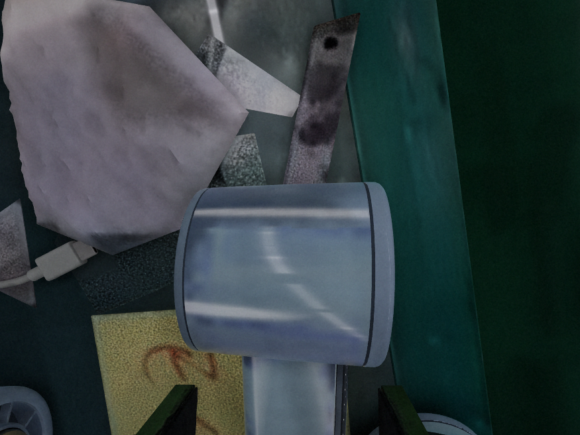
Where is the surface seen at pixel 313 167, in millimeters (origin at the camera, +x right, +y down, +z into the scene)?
(10, -20, 148)

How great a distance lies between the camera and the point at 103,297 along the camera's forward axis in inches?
6.33

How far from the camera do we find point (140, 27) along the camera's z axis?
0.140 m

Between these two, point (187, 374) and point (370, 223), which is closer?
point (370, 223)

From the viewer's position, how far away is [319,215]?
0.331 ft

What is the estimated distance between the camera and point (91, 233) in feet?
0.475

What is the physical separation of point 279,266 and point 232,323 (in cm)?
2.1

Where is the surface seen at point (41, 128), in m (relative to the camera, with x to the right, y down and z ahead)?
(-0.093, -0.033, 0.142)

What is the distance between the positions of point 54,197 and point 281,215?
97 mm

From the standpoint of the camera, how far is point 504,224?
6.69 inches

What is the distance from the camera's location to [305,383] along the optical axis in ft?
0.388

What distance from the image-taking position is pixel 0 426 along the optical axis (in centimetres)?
14.2

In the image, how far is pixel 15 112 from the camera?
0.479ft

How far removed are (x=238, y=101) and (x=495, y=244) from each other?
5.29 inches

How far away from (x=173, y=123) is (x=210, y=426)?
13.1 cm

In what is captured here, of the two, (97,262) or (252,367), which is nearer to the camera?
(252,367)

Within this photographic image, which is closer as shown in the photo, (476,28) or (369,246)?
(369,246)
